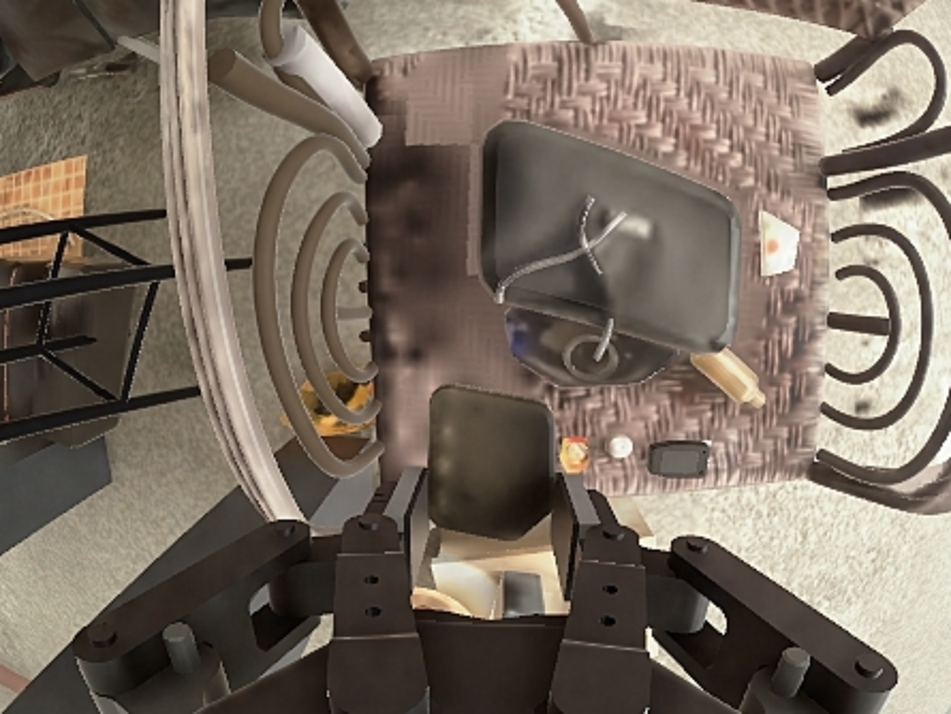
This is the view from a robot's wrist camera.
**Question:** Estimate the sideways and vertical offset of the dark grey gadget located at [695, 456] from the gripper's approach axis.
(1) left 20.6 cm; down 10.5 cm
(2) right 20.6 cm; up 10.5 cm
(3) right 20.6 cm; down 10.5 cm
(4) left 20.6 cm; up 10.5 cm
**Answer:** 3

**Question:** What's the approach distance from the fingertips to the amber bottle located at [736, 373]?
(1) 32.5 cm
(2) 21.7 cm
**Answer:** 1

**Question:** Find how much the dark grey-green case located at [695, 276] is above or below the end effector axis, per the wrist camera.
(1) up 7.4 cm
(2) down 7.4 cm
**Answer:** 1

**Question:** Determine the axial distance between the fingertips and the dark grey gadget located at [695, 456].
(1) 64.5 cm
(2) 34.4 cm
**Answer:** 2

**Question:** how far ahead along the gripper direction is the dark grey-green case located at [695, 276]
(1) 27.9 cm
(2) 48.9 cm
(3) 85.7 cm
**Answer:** 1

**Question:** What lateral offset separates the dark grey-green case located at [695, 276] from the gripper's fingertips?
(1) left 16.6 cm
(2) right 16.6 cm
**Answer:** 2

